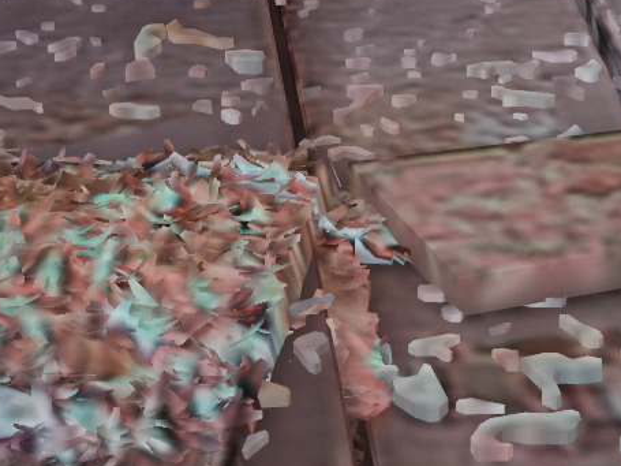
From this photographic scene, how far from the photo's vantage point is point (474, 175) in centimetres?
44.5

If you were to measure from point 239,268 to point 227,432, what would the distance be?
0.038 metres

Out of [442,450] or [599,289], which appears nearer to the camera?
[442,450]

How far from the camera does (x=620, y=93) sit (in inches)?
19.72

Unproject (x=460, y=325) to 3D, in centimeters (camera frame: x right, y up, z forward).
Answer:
(2.4, -1.5, 41.6)

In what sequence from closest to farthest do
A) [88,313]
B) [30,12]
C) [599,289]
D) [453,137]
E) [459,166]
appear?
[88,313] < [599,289] < [459,166] < [453,137] < [30,12]

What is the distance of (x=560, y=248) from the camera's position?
421 mm

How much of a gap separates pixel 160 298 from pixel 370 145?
9.1 cm

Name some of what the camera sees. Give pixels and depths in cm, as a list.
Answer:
- wood offcut (606, 194): 43.6 cm

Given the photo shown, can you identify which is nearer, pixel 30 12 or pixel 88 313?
pixel 88 313

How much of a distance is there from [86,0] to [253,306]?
14.6cm

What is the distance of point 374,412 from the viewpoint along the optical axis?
391mm

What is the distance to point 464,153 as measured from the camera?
0.453 m

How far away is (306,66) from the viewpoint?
0.507 meters

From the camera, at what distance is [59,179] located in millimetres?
432

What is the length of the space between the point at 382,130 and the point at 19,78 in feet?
0.229

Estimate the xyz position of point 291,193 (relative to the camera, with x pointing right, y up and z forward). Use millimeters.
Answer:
(-3, 7, 429)

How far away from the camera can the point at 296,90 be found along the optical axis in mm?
500
